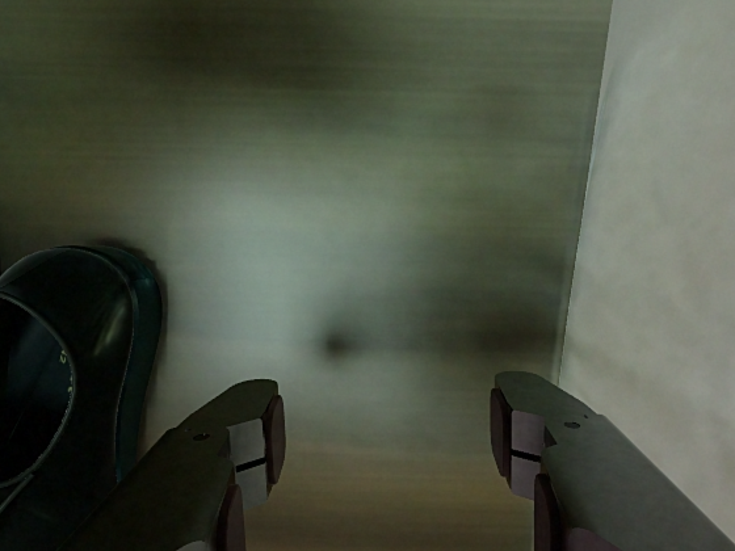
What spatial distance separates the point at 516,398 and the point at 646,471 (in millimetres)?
59

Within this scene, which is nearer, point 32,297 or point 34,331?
point 32,297

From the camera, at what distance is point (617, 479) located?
0.107m

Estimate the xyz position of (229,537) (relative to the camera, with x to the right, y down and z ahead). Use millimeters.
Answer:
(-33, 64, 106)

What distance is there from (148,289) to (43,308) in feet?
0.214

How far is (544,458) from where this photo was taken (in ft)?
0.394

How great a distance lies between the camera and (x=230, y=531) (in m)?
0.108

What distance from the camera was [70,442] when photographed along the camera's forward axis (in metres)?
0.241

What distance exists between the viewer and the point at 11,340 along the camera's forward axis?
0.272m

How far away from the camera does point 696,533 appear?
86 millimetres

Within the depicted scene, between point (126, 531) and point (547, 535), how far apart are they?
0.322 feet

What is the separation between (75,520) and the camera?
0.258 meters

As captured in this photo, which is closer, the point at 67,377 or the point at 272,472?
the point at 272,472

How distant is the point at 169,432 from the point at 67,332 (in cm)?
12.0

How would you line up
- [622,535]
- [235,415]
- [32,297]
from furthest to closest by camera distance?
[32,297]
[235,415]
[622,535]

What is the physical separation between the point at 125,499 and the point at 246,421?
5.0cm

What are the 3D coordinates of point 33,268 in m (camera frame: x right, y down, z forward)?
(-0.172, -0.003, 0.234)

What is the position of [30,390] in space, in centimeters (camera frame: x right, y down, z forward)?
(-21.2, 7.3, 28.4)

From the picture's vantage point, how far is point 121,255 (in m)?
0.282

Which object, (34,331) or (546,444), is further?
(34,331)

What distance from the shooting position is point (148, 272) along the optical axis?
291mm

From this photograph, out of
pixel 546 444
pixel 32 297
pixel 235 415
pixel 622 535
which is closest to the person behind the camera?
pixel 622 535

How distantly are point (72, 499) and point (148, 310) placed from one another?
4.42 inches
